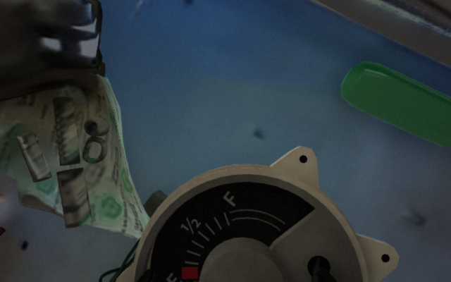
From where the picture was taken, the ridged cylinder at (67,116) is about 13.7 cm away.
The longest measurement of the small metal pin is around 2.9 cm.
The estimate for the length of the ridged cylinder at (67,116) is 3.8 cm.
